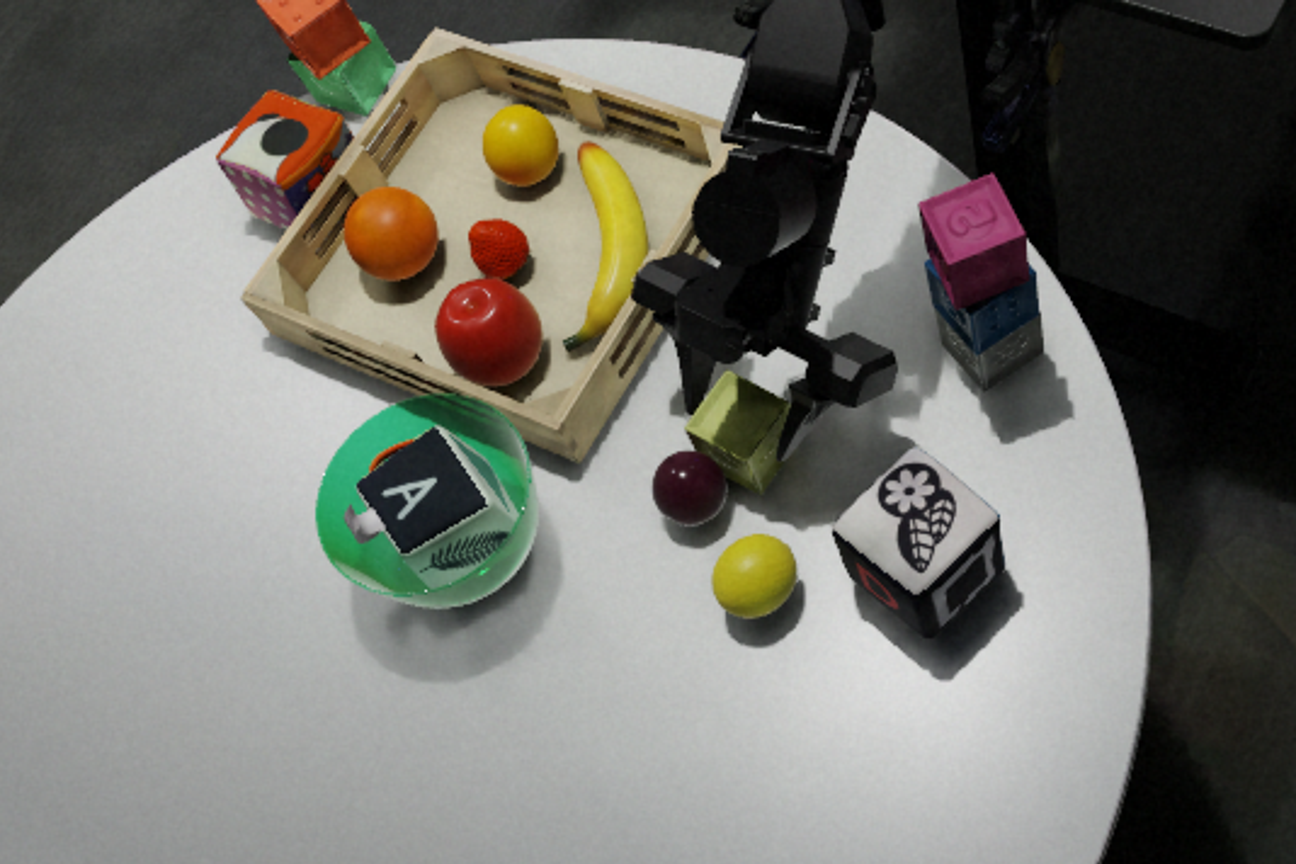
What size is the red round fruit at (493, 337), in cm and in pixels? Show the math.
True size ≈ 8.0 cm
Edge pixels: (449, 292), (527, 371)
Apparent size = √((527 − 449)² + (371 − 292)²) = 111 px
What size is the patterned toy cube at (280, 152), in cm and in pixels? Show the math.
True size ≈ 7.9 cm
Edge pixels: (240, 124), (320, 181)
Apparent size = √((320 − 240)² + (181 − 124)²) = 98 px
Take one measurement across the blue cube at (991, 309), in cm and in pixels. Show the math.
True size ≈ 7.2 cm
Edge pixels: (934, 307), (1038, 312)
Apparent size = √((1038 − 934)² + (312 − 307)²) = 104 px
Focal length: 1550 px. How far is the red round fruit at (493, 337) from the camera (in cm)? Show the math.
Depth = focal length × true size ÷ apparent size = 1550 × 8.0 ÷ 111 = 111.7 cm
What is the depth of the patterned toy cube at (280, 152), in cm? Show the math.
Depth = focal length × true size ÷ apparent size = 1550 × 7.9 ÷ 98 = 124.9 cm
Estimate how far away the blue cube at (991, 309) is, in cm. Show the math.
Depth = focal length × true size ÷ apparent size = 1550 × 7.2 ÷ 104 = 107.3 cm
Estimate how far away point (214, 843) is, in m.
1.062
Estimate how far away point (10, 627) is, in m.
1.161
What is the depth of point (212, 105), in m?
2.381
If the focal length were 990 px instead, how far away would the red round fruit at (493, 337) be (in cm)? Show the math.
Depth = focal length × true size ÷ apparent size = 990 × 8.0 ÷ 111 = 71.4 cm
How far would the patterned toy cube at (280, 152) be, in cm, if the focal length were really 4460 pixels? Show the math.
Depth = focal length × true size ÷ apparent size = 4460 × 7.9 ÷ 98 = 359.5 cm
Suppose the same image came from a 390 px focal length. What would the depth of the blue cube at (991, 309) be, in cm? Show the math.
Depth = focal length × true size ÷ apparent size = 390 × 7.2 ÷ 104 = 27.0 cm
